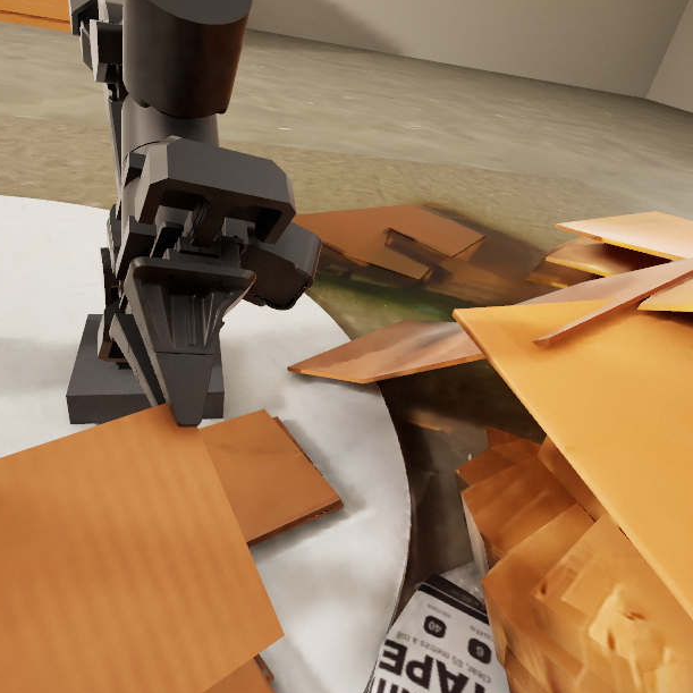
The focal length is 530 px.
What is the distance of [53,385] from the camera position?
0.54 meters

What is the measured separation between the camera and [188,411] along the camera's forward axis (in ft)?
0.83

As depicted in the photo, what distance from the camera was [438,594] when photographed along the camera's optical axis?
1.316 feet

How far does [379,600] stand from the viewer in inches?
16.03

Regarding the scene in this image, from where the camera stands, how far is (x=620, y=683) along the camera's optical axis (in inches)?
11.60

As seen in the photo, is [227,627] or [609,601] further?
[609,601]

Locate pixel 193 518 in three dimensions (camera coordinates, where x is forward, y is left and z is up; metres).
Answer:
(0.244, 0.070, -0.079)

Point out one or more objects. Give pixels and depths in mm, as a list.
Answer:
- sheet (337, 233): 1050 mm

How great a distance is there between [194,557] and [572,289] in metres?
0.46

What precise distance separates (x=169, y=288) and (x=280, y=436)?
10.97 inches

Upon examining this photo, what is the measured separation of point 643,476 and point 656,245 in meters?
0.44

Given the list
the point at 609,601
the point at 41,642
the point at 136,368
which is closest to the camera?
the point at 41,642

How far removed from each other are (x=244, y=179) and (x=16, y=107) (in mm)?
1555

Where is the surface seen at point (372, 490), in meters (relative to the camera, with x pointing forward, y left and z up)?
(0.496, -0.024, -0.134)

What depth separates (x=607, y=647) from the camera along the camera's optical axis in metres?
0.29

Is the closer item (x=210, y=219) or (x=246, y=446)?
(x=210, y=219)

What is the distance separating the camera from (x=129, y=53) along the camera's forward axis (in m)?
0.26

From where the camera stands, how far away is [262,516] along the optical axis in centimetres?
43.1
